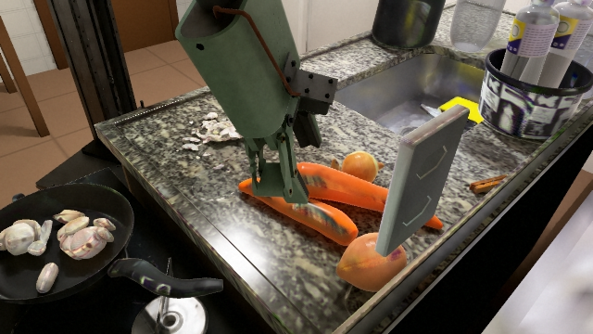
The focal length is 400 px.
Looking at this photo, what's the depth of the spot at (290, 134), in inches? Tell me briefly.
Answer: Close to 13.0 in.
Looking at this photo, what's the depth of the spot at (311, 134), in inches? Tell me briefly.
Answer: Close to 16.1 in.
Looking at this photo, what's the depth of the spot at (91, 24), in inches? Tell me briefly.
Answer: Close to 45.9 in.
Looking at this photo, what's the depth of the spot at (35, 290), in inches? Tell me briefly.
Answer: Close to 18.0 in.
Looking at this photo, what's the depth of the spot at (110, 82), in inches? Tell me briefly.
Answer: Close to 49.3 in.
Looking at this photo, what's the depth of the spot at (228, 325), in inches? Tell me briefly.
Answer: Close to 18.7 in.
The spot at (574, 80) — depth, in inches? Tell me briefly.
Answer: The spot at (574, 80) sits about 27.4 in away.
